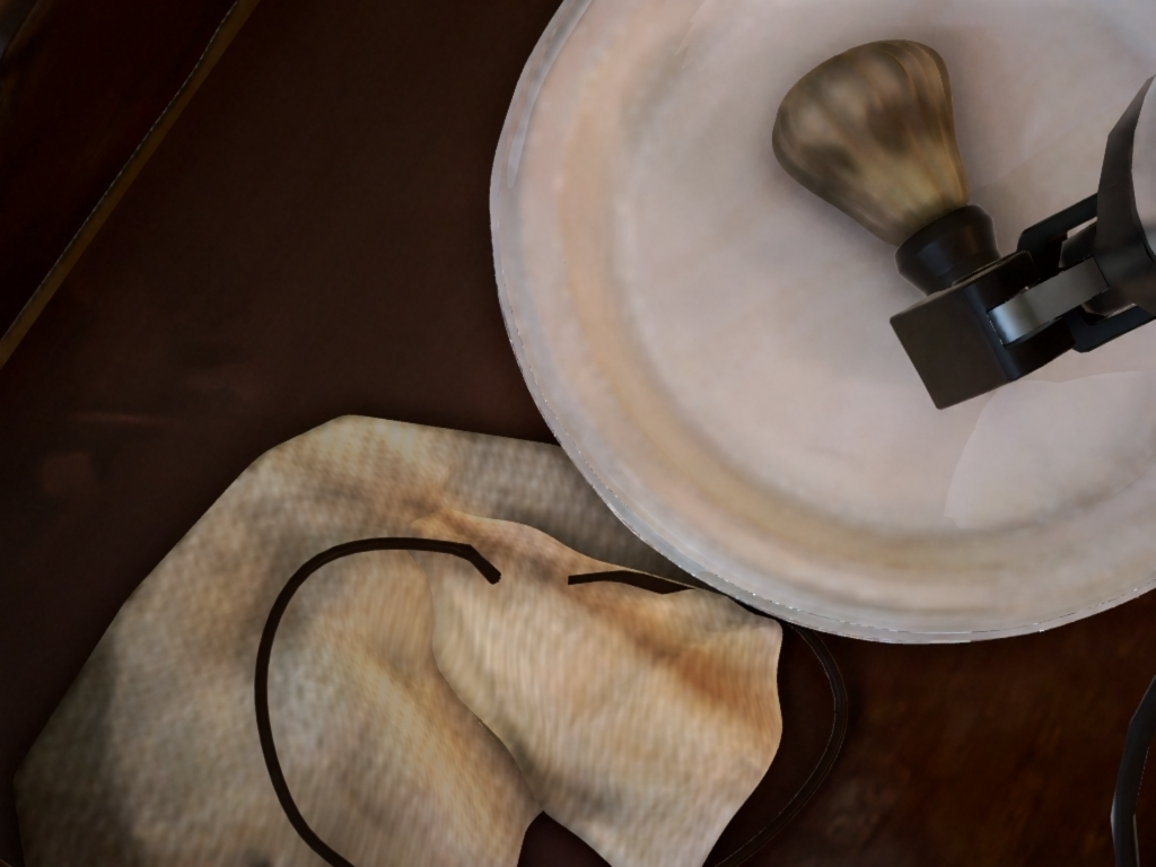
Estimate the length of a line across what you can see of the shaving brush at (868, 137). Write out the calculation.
Real size ≈ 7.3 cm
Edge pixels: (843, 52), (913, 286)
Apparent size = √((913 - 843)² + (286 - 52)²) = 244 px
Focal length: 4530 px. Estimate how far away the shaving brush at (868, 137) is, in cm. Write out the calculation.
Depth = focal length × real size / apparent size = 4530 × 7.3 / 244 = 135.5 cm
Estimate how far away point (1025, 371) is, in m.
1.101
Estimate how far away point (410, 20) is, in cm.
142.4
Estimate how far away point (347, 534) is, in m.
1.332
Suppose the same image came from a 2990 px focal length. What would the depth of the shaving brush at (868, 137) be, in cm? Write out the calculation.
Depth = focal length × real size / apparent size = 2990 × 7.3 / 244 = 89.5 cm
